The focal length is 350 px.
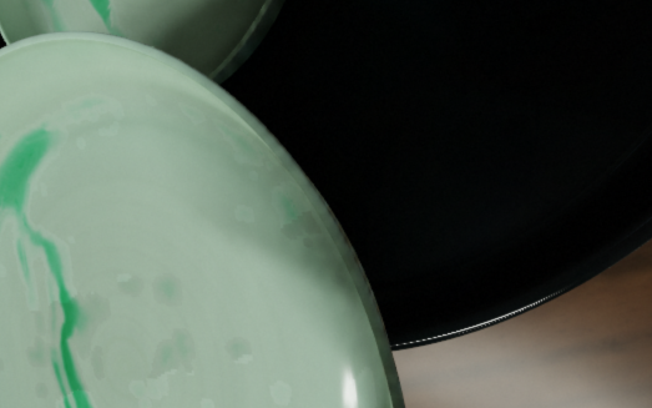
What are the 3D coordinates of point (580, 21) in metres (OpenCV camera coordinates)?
(0.088, -0.063, 0.115)

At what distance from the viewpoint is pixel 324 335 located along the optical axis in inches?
3.32

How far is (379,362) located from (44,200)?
0.121 metres

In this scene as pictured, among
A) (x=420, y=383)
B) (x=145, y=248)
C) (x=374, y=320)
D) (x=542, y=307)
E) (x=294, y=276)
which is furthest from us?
(x=420, y=383)

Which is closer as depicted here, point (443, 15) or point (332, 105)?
point (443, 15)

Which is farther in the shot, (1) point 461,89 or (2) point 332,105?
(2) point 332,105

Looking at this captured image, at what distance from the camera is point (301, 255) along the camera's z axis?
86mm

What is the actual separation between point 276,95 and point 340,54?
3.5 centimetres

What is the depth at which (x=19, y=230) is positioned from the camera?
0.132m

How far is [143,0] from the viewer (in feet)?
0.595

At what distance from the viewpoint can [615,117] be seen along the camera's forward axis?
0.113m

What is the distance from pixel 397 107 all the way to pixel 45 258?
136 millimetres

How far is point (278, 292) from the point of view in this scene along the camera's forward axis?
0.292ft

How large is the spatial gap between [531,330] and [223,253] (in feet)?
0.390

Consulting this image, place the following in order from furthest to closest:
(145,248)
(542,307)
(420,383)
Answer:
(420,383)
(542,307)
(145,248)

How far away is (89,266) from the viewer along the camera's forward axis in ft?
0.387

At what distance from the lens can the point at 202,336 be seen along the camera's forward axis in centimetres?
10.0

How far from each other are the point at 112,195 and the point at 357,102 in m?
0.094

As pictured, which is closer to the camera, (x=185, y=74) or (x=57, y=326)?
(x=185, y=74)

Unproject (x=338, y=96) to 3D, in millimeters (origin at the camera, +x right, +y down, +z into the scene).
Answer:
(6, -46, 151)

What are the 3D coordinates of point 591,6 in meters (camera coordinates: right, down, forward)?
(0.091, -0.067, 0.113)

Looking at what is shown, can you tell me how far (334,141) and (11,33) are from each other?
0.180m

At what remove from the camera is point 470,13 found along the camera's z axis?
128 millimetres
